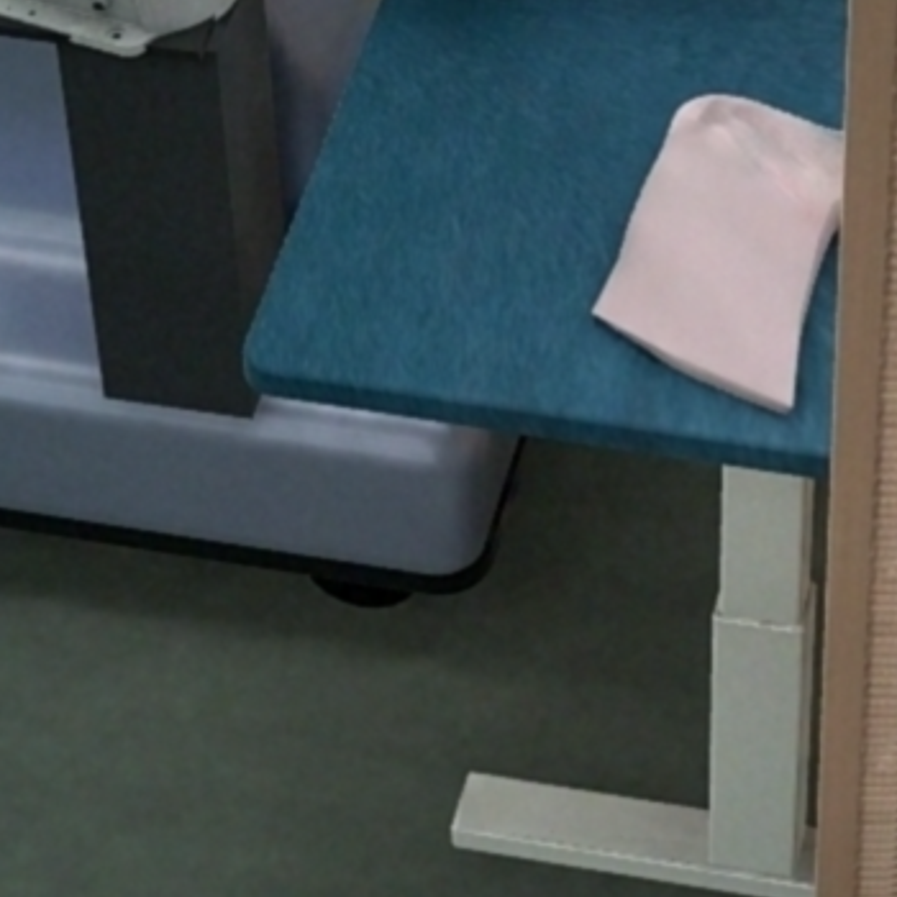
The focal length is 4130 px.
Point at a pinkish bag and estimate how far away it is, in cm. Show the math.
Location: (744, 190)
Endpoints: (633, 210), (817, 274)
Span in the image = √((817 - 633)² + (274 - 210)²) = 195 px
Real span ≈ 15.5 cm
Depth = focal length × real span / span in the image = 4130 × 15.5 / 195 = 328.3 cm
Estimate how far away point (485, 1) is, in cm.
348.7
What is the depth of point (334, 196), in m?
3.317
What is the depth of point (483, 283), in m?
3.249
